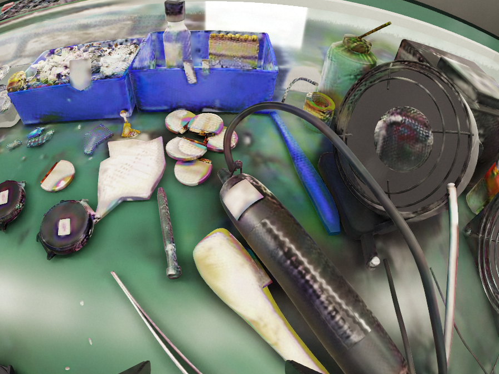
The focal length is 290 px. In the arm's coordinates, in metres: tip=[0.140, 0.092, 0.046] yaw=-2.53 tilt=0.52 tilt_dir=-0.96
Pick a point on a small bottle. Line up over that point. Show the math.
Small bottle: at (179, 40)
Where the gripper would land: (216, 371)
Error right in the picture ≈ -0.035 m
Error up in the picture ≈ 0.267 m
Picture right, in the arm's axes = (cos(yaw), sin(yaw)) = (cos(-2.53), sin(-2.53)) = (-0.819, -0.574)
Picture up, in the arm's axes = (-sin(yaw), cos(yaw)) = (0.574, -0.819)
Move = error right * picture right + error up * picture up = -0.035 * (-0.819, -0.574) + 0.267 * (0.574, -0.819) = (0.182, -0.199) m
Goal = tip + move = (0.140, 0.092) + (0.182, -0.199) = (0.322, -0.107) m
Distance to move = sqrt(0.182^2 + (-0.199)^2) = 0.270 m
Lined up before moving (within 0.02 m)? 0.270 >= 0.02, so no
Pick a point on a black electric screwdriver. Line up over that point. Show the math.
Black electric screwdriver: at (319, 295)
Where the gripper would land: (216, 371)
Error right in the picture ≈ 0.057 m
Error up in the picture ≈ 0.038 m
Picture right, in the arm's axes = (cos(yaw), sin(yaw)) = (cos(-2.53), sin(-2.53)) = (-0.819, -0.574)
Picture up, in the arm's axes = (-sin(yaw), cos(yaw)) = (0.574, -0.819)
Move = error right * picture right + error up * picture up = 0.057 * (-0.819, -0.574) + 0.038 * (0.574, -0.819) = (-0.025, -0.064) m
Goal = tip + move = (0.140, 0.092) + (-0.025, -0.064) = (0.115, 0.028) m
Distance to move = sqrt((-0.025)^2 + (-0.064)^2) = 0.069 m
Lined up before moving (within 0.02 m)? 0.069 >= 0.02, so no
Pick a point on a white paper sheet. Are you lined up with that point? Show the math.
White paper sheet: at (125, 171)
Where the gripper would land: (216, 371)
Error right in the picture ≈ -0.076 m
Error up in the picture ≈ 0.151 m
Picture right, in the arm's axes = (cos(yaw), sin(yaw)) = (cos(-2.53), sin(-2.53)) = (-0.819, -0.574)
Picture up, in the arm's axes = (-sin(yaw), cos(yaw)) = (0.574, -0.819)
Move = error right * picture right + error up * picture up = -0.076 * (-0.819, -0.574) + 0.151 * (0.574, -0.819) = (0.149, -0.080) m
Goal = tip + move = (0.140, 0.092) + (0.149, -0.080) = (0.289, 0.012) m
Distance to move = sqrt(0.149^2 + (-0.080)^2) = 0.169 m
Lined up (within 0.02 m)? 0.169 >= 0.02, so no
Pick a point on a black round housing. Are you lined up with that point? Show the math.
Black round housing: at (78, 222)
Where the gripper would land: (216, 371)
Error right in the picture ≈ -0.103 m
Error up in the picture ≈ 0.098 m
Picture right, in the arm's axes = (cos(yaw), sin(yaw)) = (cos(-2.53), sin(-2.53)) = (-0.819, -0.574)
Picture up, in the arm's axes = (-sin(yaw), cos(yaw)) = (0.574, -0.819)
Move = error right * picture right + error up * picture up = -0.103 * (-0.819, -0.574) + 0.098 * (0.574, -0.819) = (0.141, -0.021) m
Goal = tip + move = (0.140, 0.092) + (0.141, -0.021) = (0.281, 0.071) m
Distance to move = sqrt(0.141^2 + (-0.021)^2) = 0.143 m
Lined up (within 0.02 m)? 0.143 >= 0.02, so no
